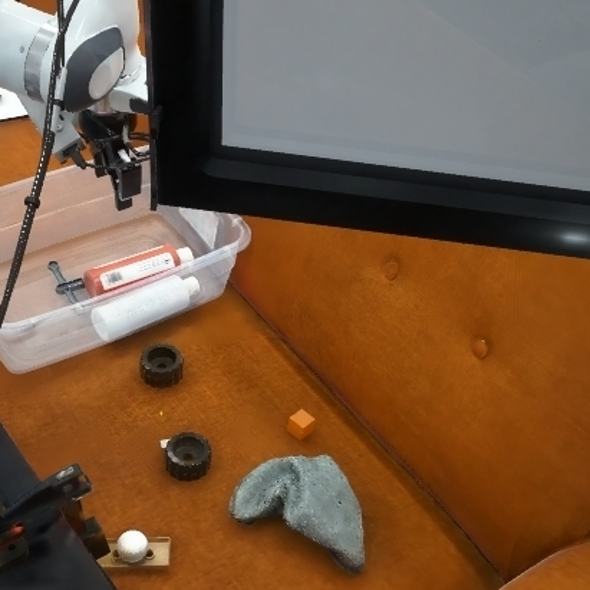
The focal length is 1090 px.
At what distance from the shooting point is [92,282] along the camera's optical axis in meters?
1.58

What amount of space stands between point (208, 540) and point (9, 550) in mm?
416

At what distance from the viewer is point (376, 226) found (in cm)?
78.6

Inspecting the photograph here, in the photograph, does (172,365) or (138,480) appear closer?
(138,480)

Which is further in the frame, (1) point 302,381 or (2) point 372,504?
(1) point 302,381

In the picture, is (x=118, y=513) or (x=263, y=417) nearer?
(x=118, y=513)

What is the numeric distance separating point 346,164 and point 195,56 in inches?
5.11

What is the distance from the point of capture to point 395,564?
1334 mm

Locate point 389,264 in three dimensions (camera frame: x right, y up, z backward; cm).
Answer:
(12.1, 3.8, -139.2)

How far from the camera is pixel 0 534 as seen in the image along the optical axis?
37.73 inches

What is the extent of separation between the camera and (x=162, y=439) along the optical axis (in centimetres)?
144.7

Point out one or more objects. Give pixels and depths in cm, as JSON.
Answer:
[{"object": "dark toy wheel", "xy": [190, 444], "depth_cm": 142.4}, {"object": "black-framed rectangular panel", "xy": [487, 12], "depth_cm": 68.1}, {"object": "dark ribbed ring", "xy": [168, 373], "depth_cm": 149.5}]

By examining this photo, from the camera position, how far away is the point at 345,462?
144.9 cm

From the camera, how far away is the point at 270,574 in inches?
51.42

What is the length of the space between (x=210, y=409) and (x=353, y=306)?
0.810 ft

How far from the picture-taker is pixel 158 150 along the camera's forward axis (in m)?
0.77

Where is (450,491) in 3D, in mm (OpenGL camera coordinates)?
(193, -244, -1346)

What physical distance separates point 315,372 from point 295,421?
0.10 metres
